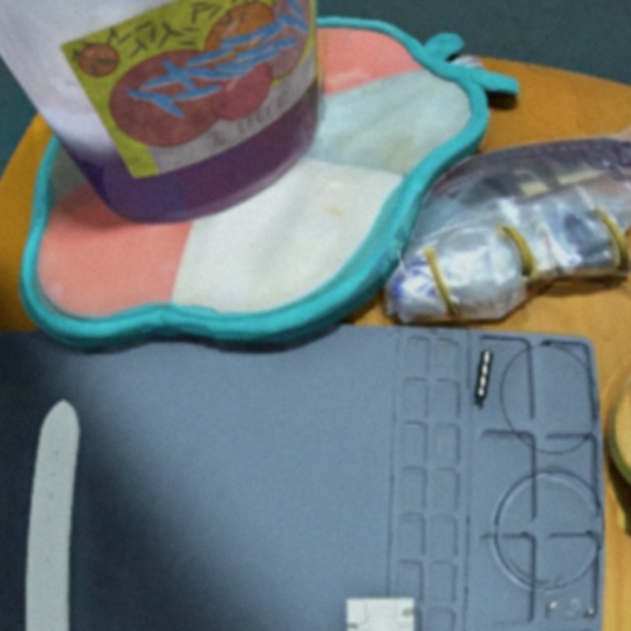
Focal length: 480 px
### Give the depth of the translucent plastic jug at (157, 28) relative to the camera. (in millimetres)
93mm

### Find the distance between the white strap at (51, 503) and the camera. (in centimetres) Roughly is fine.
13cm

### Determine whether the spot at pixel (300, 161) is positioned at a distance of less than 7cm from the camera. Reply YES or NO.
NO

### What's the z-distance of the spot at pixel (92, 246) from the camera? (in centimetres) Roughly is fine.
16cm

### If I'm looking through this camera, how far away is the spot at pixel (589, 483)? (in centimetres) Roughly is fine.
12cm

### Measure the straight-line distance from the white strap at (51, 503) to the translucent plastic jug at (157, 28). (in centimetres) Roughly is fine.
14cm

